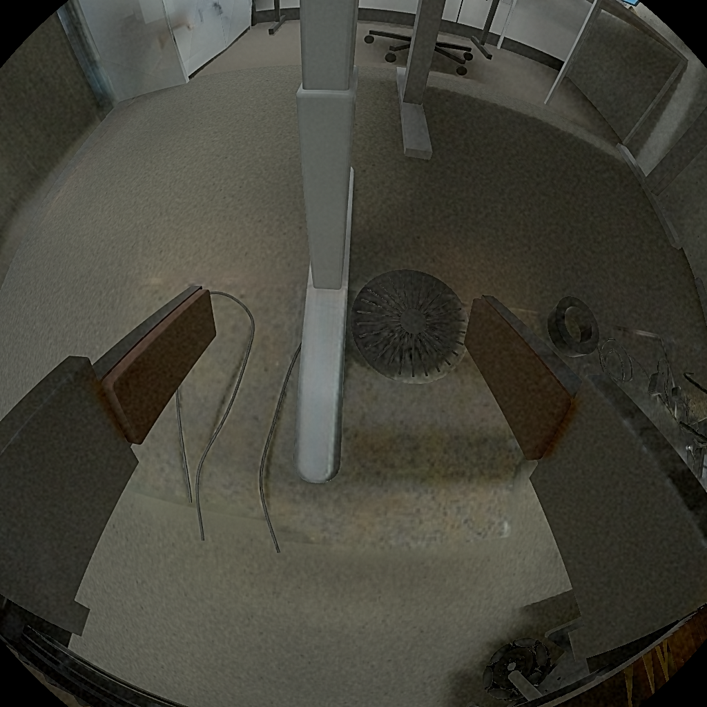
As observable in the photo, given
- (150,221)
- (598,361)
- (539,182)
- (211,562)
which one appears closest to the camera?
(211,562)

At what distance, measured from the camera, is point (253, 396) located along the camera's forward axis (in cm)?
50.6

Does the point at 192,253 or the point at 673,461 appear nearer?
the point at 673,461

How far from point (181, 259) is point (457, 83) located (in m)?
1.262

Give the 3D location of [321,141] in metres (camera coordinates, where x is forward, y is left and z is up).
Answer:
(0.244, 0.030, 0.197)

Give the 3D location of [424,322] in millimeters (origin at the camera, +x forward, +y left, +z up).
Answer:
(538, -126, 54)

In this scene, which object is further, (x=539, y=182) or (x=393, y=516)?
(x=539, y=182)

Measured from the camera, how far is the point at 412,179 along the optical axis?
67.6 centimetres

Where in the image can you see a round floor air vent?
[417,330]

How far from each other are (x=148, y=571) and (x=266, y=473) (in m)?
0.327

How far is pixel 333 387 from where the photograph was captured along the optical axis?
484 mm

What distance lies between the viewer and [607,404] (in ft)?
0.113

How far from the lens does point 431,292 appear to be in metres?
0.561

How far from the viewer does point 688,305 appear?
25.98 inches

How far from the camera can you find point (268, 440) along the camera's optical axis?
48.1 cm

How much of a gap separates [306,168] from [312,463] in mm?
393

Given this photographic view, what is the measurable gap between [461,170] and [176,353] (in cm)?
86.7

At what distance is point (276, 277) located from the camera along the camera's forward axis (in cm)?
57.4
